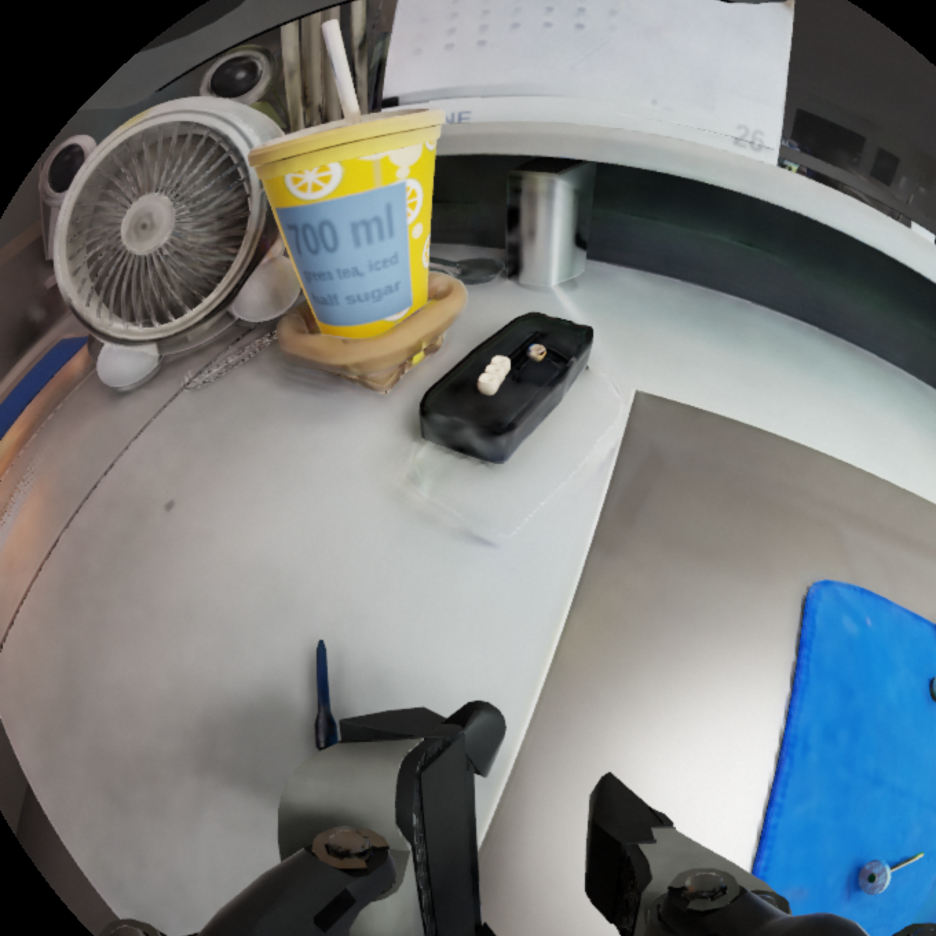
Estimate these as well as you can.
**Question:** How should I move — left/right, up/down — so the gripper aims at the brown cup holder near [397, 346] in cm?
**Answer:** left: 6.9, then up: 16.9

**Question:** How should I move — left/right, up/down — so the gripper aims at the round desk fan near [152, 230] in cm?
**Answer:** left: 27.9, then up: 28.6

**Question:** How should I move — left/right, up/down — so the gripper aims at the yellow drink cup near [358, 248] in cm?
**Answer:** left: 8.2, then up: 20.1

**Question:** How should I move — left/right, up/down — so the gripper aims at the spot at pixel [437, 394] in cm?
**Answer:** left: 4.7, then up: 14.2

